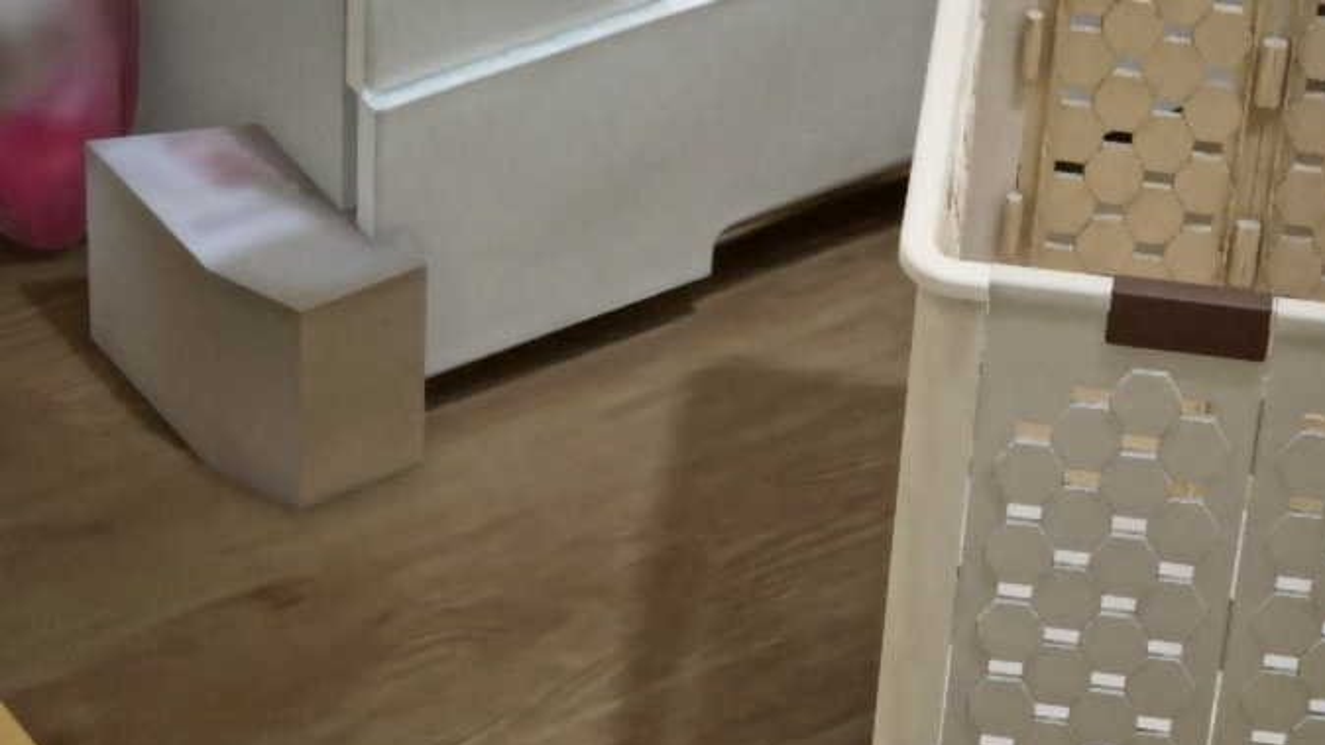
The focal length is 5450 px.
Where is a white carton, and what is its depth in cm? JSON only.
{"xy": [291, 313], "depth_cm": 266.6}
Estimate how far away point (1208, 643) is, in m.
2.204
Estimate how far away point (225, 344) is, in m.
2.707
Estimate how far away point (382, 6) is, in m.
2.624
